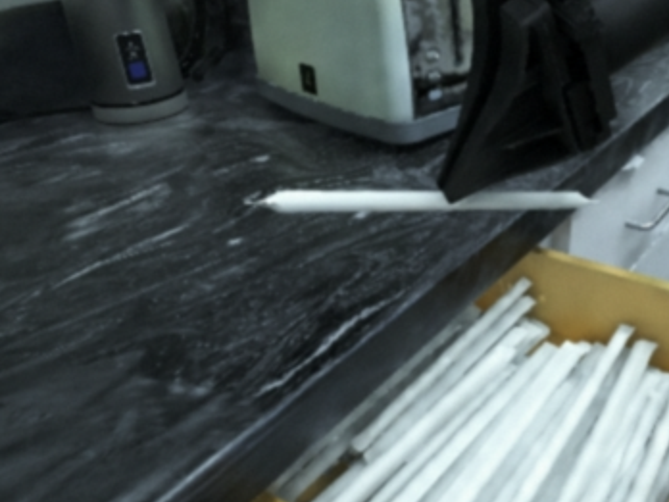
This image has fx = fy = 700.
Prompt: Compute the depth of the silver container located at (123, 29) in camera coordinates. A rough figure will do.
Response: 74 cm

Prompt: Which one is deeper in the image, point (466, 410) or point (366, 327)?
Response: point (466, 410)

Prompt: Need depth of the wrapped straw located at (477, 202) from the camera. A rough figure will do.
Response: 43 cm

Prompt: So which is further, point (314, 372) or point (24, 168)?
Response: point (24, 168)

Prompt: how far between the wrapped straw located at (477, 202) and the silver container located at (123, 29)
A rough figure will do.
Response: 46 cm

